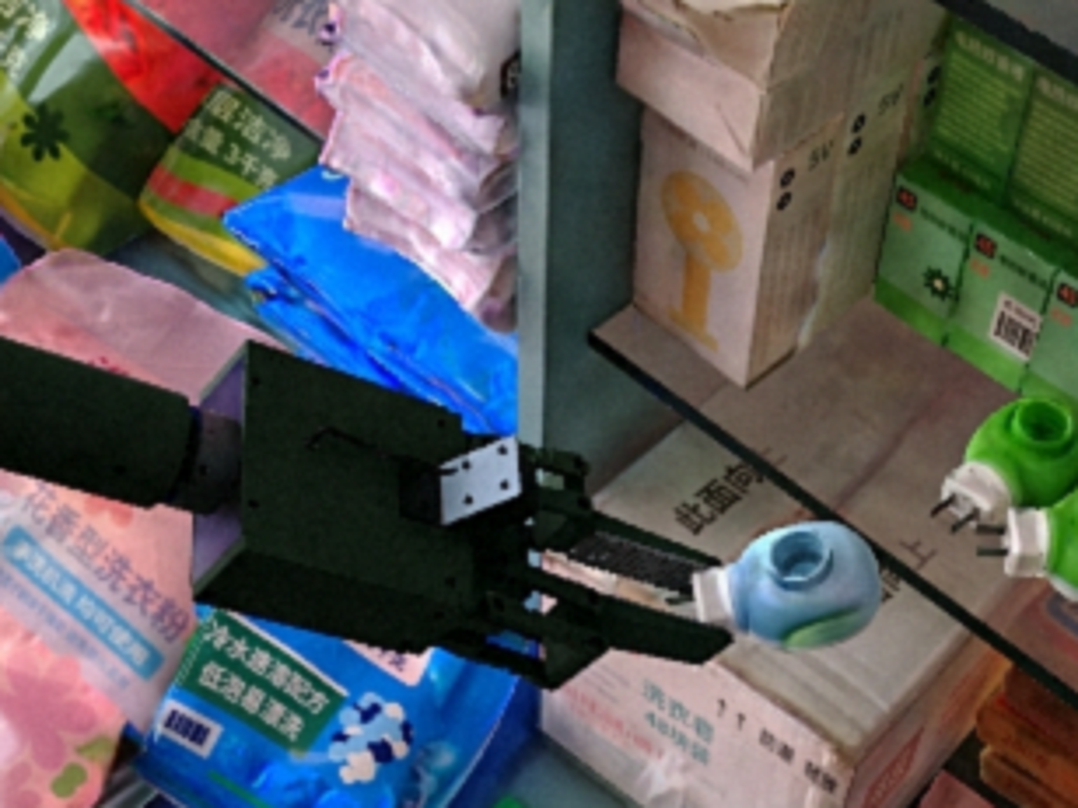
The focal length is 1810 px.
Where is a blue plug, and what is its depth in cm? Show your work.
Pixel: (778, 585)
Opposite edges: (701, 622), (877, 563)
Apparent size = √((877 - 701)² + (622 - 563)²) = 186 px
Physical size ≈ 7.8 cm
Distance from the camera = focal length · physical size / apparent size = 1810 · 7.8 / 186 = 75.9 cm
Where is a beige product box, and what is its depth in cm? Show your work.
Pixel: (698, 215)
Opposite edges: (637, 244), (825, 253)
Apparent size = √((825 - 637)² + (253 - 244)²) = 188 px
Physical size ≈ 9.1 cm
Distance from the camera = focal length · physical size / apparent size = 1810 · 9.1 / 188 = 87.6 cm
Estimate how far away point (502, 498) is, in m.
0.668
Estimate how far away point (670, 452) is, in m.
0.978
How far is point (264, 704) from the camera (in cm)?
97.7
